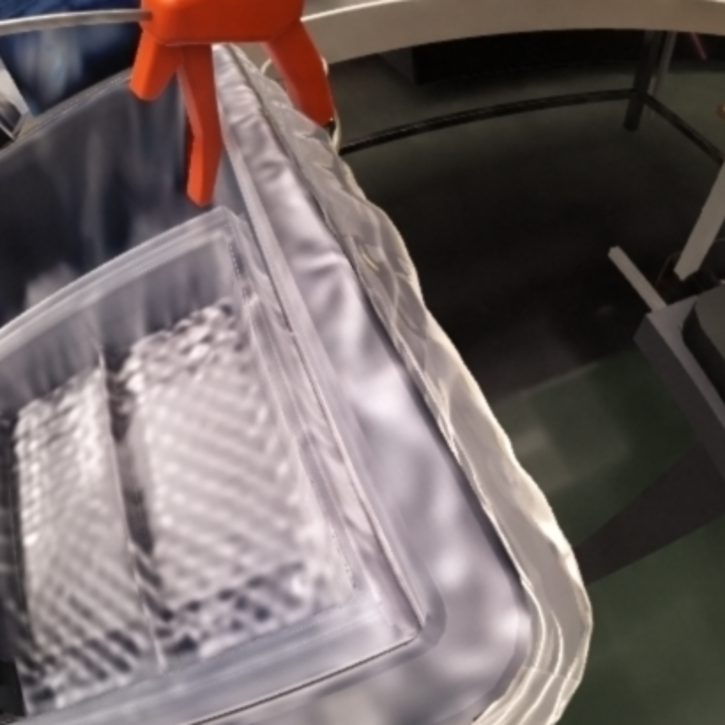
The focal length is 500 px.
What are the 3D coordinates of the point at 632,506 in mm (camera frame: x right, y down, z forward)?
(198, 103, 319)

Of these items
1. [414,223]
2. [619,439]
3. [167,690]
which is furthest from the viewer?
[414,223]

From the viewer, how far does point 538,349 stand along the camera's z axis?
2.968ft

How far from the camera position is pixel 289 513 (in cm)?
25.1

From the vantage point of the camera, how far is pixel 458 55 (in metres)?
1.294

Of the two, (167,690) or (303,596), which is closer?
(167,690)

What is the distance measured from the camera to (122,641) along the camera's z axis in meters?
0.225

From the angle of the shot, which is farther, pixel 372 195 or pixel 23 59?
pixel 372 195

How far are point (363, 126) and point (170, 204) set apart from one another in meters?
1.242

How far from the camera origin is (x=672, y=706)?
0.528 meters

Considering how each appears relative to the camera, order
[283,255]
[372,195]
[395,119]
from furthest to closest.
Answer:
[395,119] → [372,195] → [283,255]

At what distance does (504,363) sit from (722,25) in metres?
0.676

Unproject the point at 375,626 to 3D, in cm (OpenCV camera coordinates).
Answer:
(0.3, 10.2, 17.5)

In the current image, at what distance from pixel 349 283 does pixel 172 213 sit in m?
0.260

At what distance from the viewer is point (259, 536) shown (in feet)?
0.810

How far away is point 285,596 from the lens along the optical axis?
0.747 feet

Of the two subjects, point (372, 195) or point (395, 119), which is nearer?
point (372, 195)

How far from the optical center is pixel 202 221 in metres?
0.316

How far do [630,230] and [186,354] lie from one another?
1.076m

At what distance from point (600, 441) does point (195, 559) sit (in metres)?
0.740

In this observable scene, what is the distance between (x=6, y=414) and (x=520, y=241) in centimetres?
101.3

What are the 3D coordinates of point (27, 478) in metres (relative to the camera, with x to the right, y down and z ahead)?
(-0.237, 0.071, 0.291)

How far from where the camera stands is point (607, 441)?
2.576ft
